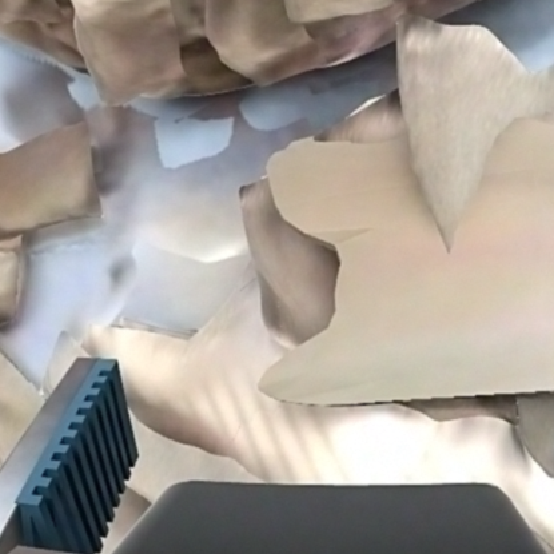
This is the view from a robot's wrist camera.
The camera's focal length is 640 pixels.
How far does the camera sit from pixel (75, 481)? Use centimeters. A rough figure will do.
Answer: 10 centimeters.
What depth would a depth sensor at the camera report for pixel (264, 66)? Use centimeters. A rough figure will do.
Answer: 33 centimeters.
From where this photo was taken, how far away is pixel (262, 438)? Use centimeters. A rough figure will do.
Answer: 30 centimeters.
